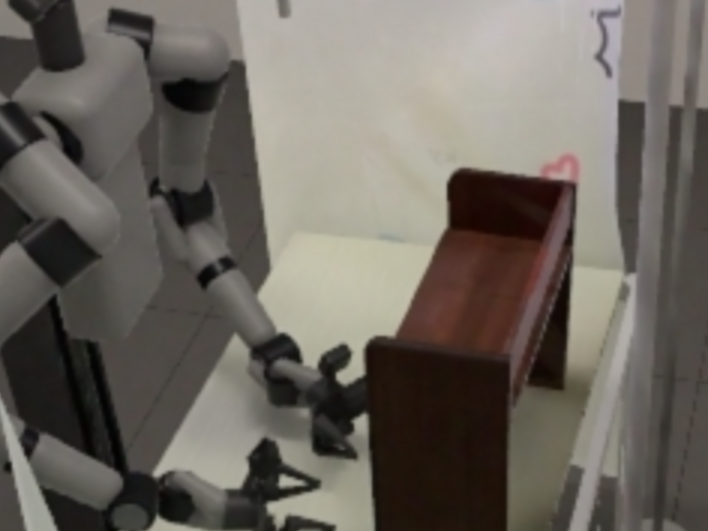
farthest of the spot at x=382, y=346 and the spot at x=205, y=103:
spot at x=205, y=103
direct distance the reddish-brown wooden desk shelf at x=511, y=238–the spot at x=190, y=43 (metres):
0.52
the spot at x=205, y=103 / the spot at x=541, y=370 distance (metres):
0.64
range to the reddish-brown wooden desk shelf at x=511, y=238 (metres):
2.17
the spot at x=112, y=289 depth (metres):
2.13
farther of the spot at x=469, y=340 and the spot at x=541, y=370:
spot at x=541, y=370
camera range to the spot at x=187, y=79 (metres):
2.15
